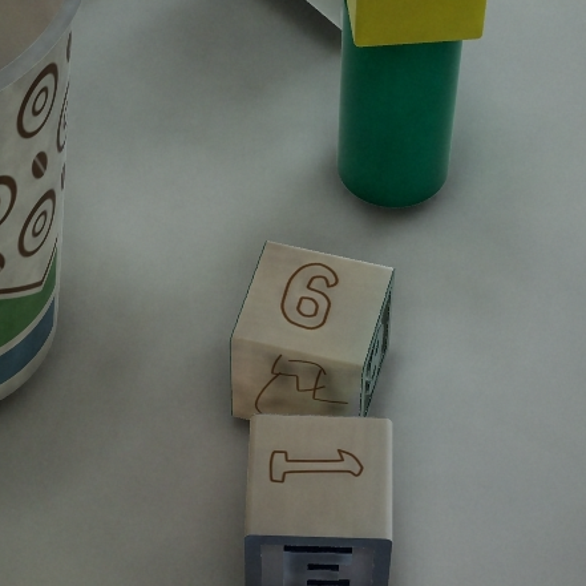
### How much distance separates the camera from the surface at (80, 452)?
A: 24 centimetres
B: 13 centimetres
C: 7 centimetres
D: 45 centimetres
D

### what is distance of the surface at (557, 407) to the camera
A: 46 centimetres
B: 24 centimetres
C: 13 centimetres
A

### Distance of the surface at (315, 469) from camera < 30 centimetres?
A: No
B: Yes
A

